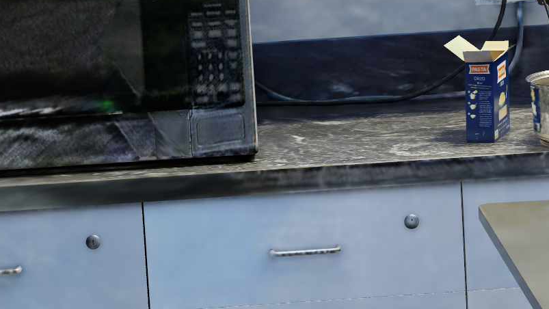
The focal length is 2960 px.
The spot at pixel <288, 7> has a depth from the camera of 5.0m.
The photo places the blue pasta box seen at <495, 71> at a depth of 4.6m.
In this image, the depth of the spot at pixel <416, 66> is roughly 5.0m.
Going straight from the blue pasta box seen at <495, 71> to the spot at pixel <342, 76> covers 0.5m.
